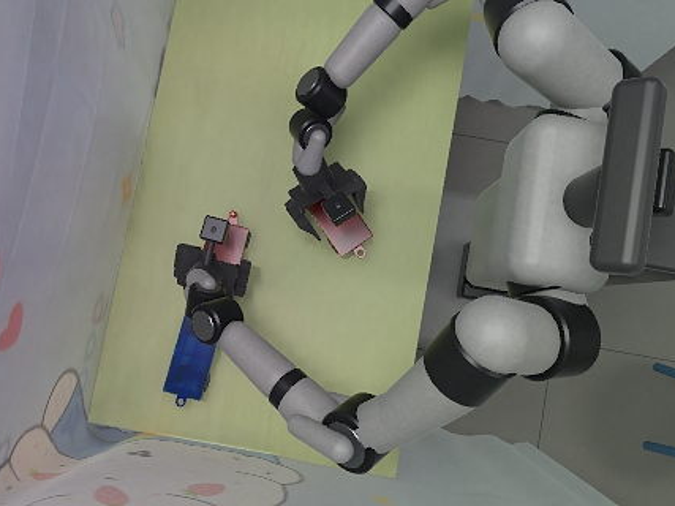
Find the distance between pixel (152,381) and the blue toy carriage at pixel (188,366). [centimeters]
Approx. 9.7 centimeters
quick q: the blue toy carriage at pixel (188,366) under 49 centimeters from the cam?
No
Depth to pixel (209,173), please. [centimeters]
Approx. 122.1 centimeters
